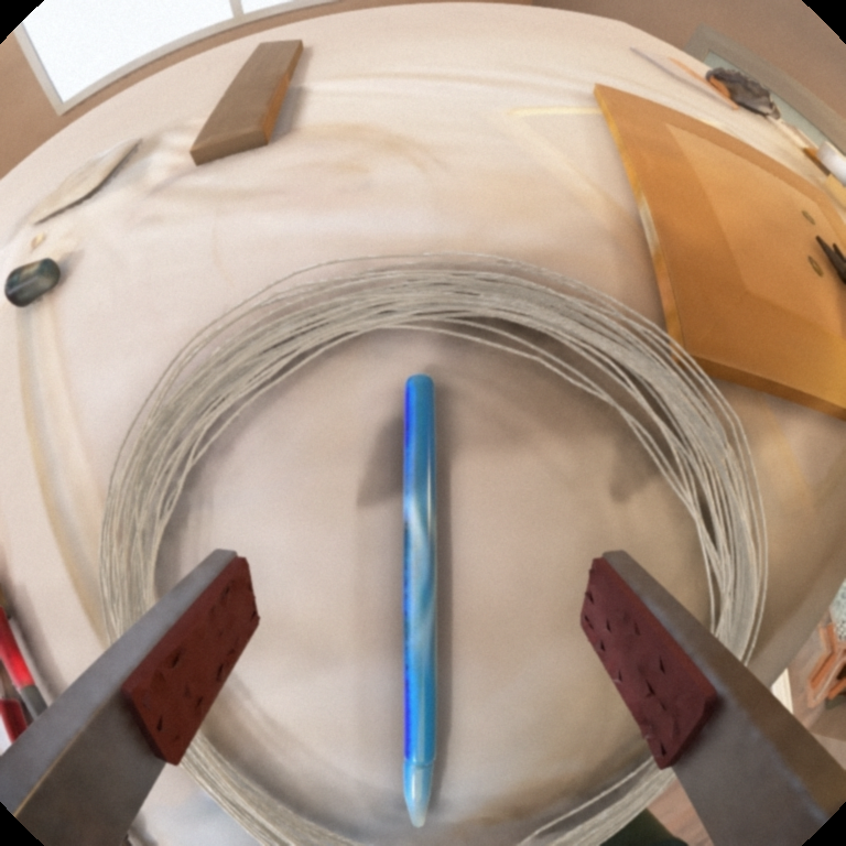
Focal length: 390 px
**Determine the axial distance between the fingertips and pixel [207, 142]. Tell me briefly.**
12.7 centimeters.

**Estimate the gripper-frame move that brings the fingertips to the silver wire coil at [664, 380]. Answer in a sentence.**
You'd move 7.8 centimeters right, 4.1 centimeters up and 4.5 centimeters forward.

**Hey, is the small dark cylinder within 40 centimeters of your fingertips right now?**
yep

